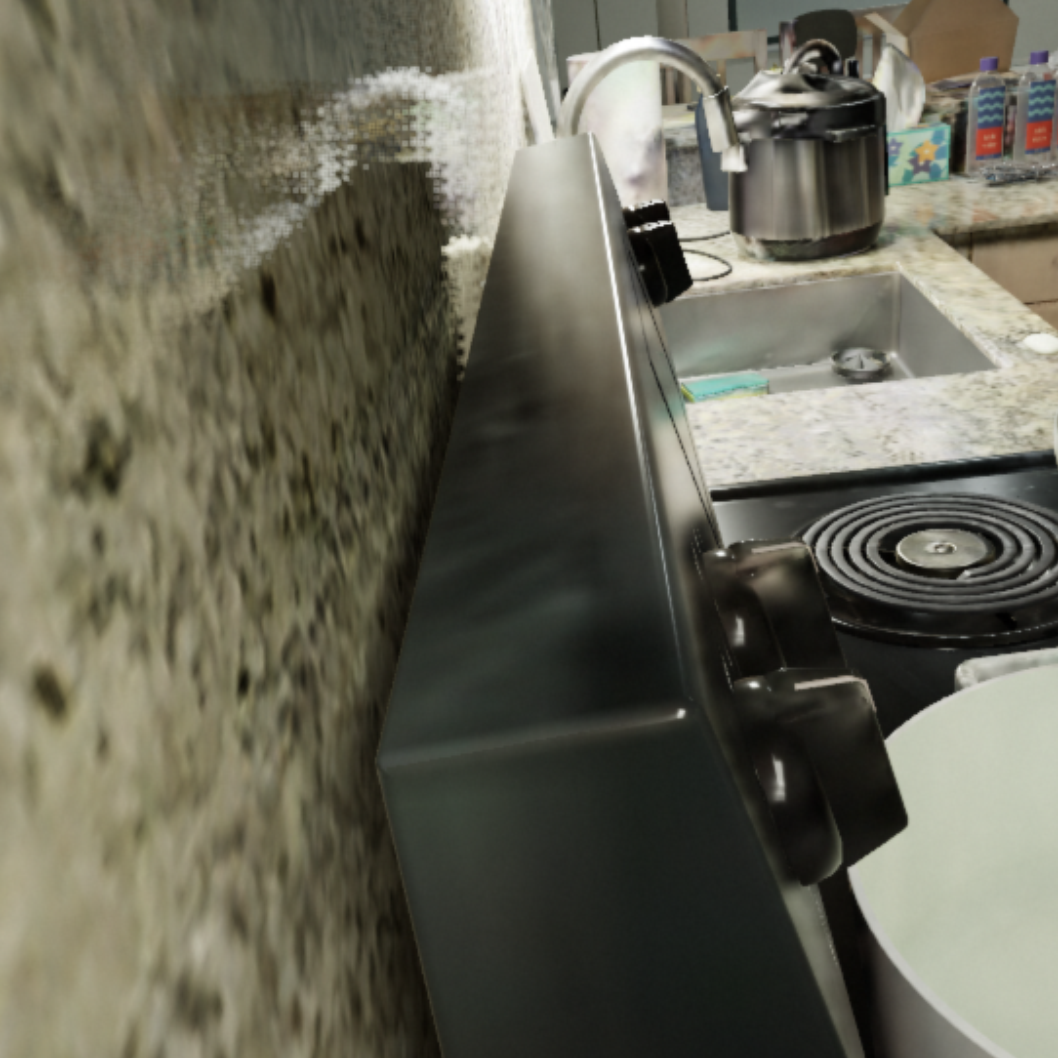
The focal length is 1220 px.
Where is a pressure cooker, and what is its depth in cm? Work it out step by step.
Position in the image: (785, 125)
Opposite edges: (801, 44), (809, 261)
Size in the image = √((809 − 801)² + (261 − 44)²) = 217 px
Actual size ≈ 31.6 cm
Depth = focal length × actual size / size in the image = 1220 × 31.6 / 217 = 177.7 cm
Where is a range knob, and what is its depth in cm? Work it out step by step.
Position in the image: (857, 805)
Opposite edges: (794, 667), (854, 864)
Size in the image = √((854 − 794)² + (864 − 667)²) = 206 px
Actual size ≈ 5.0 cm
Depth = focal length × actual size / size in the image = 1220 × 5.0 / 206 = 29.6 cm
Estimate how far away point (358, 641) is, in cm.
36.0
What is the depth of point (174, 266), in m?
0.23
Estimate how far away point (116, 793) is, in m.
0.19
